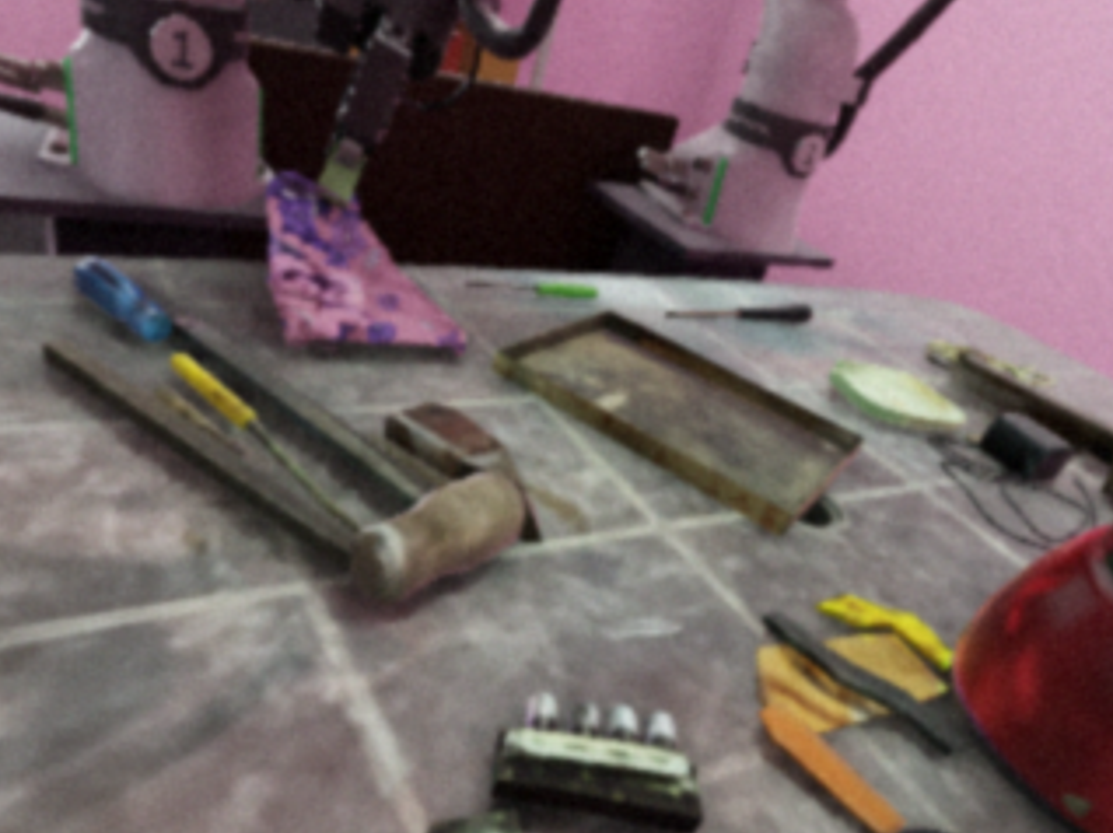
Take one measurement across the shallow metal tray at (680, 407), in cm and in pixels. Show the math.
True span ≈ 22.9 cm
Opposite edges: (549, 331), (825, 489)
Span in the image = √((825 - 549)² + (489 - 331)²) = 318 px
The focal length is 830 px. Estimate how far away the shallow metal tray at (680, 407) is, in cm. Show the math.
Distance = focal length × true span / span in the image = 830 × 22.9 / 318 = 59.8 cm
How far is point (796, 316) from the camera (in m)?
0.802
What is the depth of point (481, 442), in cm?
45.0
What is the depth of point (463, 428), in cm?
45.8
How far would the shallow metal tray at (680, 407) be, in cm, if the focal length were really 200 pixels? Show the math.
Distance = focal length × true span / span in the image = 200 × 22.9 / 318 = 14.4 cm
